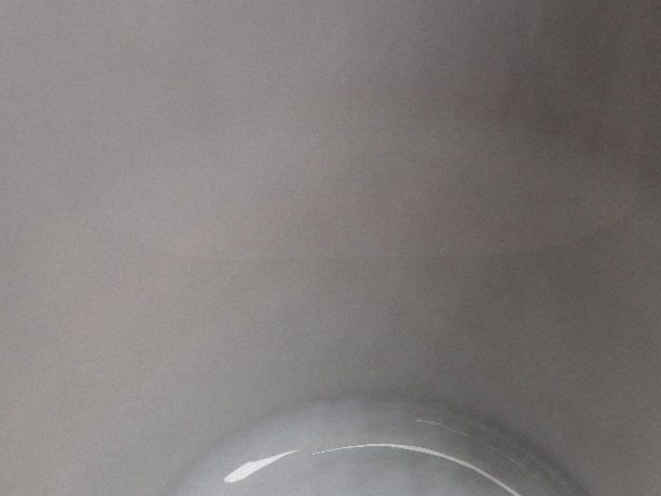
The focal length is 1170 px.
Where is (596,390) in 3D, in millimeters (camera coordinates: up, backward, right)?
(-16, -128, 29)

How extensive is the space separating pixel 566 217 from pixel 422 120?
17 millimetres

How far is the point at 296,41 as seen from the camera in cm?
10.6

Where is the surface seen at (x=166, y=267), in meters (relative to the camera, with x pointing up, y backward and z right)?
(-0.002, -0.120, -0.017)

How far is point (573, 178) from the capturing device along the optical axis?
11.1 cm

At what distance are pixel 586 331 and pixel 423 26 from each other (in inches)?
1.54

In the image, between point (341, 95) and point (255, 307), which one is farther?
point (255, 307)

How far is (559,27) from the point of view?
0.100 m

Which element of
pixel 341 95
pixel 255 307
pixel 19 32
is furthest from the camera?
pixel 255 307

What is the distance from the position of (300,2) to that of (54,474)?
5.3 cm

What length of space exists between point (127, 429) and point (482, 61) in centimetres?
5.7

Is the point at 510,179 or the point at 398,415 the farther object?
the point at 398,415

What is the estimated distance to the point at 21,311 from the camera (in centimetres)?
10.5

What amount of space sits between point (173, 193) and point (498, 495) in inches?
2.36

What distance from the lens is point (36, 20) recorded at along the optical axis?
9.2cm

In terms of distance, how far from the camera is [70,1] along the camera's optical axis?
0.307ft

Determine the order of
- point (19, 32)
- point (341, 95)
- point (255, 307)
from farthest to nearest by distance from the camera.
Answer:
point (255, 307) → point (341, 95) → point (19, 32)

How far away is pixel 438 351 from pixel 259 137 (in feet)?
0.134

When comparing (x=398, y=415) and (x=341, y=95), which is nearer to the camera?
(x=341, y=95)

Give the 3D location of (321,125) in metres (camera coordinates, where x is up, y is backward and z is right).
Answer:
(0.012, -0.114, -0.001)

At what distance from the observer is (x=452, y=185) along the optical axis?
0.119 m

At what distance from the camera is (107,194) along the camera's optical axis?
108 millimetres

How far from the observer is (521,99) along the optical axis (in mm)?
108
